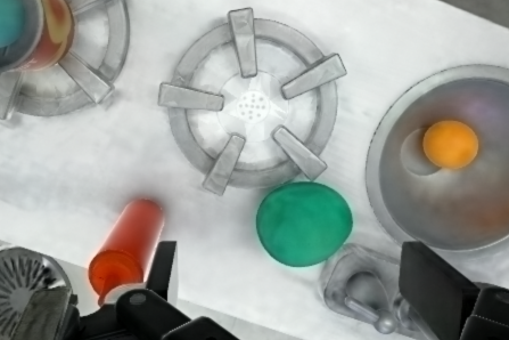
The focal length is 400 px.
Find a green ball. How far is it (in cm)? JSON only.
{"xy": [319, 223], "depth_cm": 27.0}
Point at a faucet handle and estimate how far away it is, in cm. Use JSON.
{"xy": [363, 285], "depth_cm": 31.0}
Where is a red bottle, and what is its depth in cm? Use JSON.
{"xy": [145, 224], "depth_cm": 28.6}
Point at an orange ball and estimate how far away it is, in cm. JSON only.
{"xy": [445, 139], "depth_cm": 34.8}
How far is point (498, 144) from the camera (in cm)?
36.5
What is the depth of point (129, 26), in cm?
30.1
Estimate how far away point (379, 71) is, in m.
0.313
